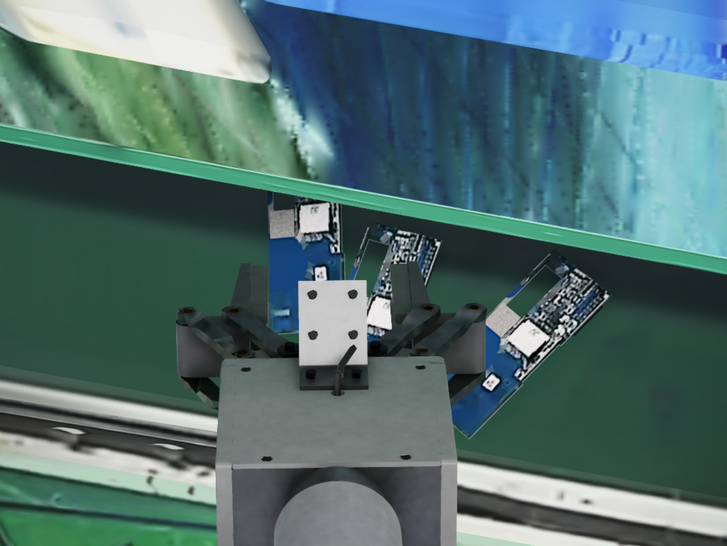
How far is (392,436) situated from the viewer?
1.007m

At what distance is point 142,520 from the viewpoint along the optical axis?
1247 millimetres

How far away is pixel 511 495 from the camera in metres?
1.255

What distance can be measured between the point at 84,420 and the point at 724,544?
0.304 m

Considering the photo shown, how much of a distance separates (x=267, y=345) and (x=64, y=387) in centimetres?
20.1

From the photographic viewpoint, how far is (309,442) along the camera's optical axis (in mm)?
1003

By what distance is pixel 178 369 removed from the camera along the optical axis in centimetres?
113.3

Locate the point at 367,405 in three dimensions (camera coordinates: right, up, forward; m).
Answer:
(0.002, -0.051, 1.032)

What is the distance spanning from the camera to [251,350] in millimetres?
1089

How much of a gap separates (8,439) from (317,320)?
0.253 m

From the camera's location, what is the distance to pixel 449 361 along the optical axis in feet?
3.711

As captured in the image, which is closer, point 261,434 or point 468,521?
point 261,434

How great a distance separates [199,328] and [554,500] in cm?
23.0

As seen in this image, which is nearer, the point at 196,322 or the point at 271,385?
the point at 271,385

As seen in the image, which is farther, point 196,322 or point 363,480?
point 196,322

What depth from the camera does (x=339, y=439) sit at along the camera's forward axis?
1005 mm

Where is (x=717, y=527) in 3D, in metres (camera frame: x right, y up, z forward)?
(0.166, -0.119, 1.253)
